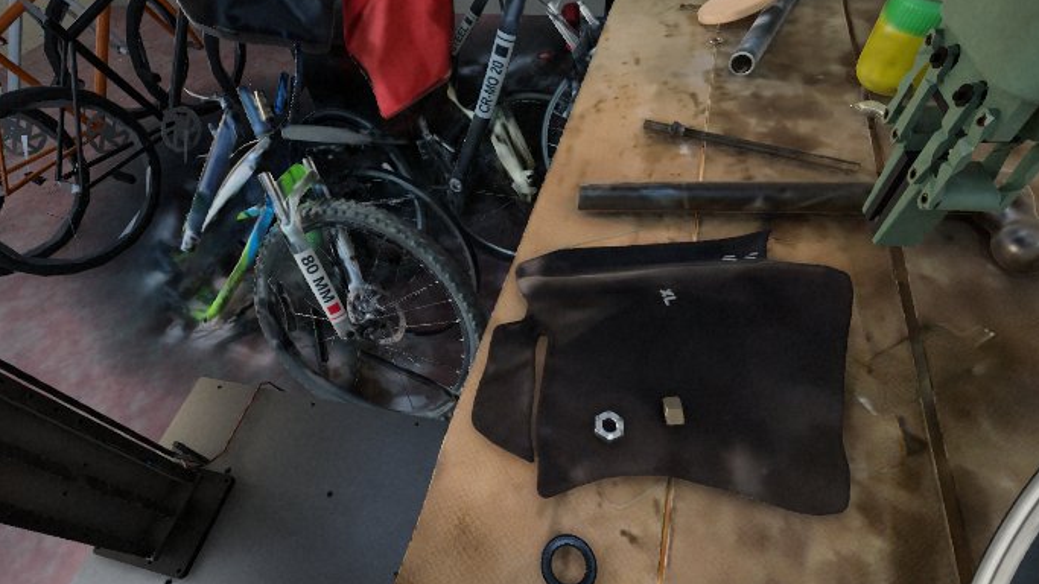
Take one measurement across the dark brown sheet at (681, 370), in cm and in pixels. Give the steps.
True span ≈ 22.9 cm
Opposite edges: (485, 367), (844, 373)
Span in the image = √((844 - 485)² + (373 - 367)²) = 359 px
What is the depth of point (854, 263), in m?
0.36
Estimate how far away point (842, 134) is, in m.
0.46
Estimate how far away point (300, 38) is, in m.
0.93
